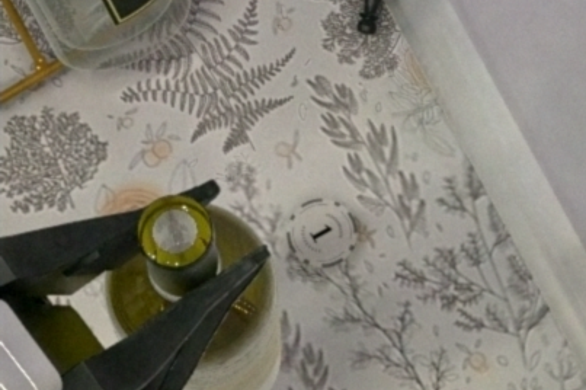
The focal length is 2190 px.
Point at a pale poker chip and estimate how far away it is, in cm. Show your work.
Pixel: (324, 229)
Endpoints: (286, 232), (357, 232)
Span in pixels = 357 - 286 = 71 px
True span ≈ 3.9 cm
Depth = focal length × true span / span in pixels = 2190 × 3.9 / 71 = 120.3 cm
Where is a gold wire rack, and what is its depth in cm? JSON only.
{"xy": [16, 22], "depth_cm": 118.3}
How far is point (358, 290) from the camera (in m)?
1.205
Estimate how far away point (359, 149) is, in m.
1.224
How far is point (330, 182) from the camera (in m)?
1.218
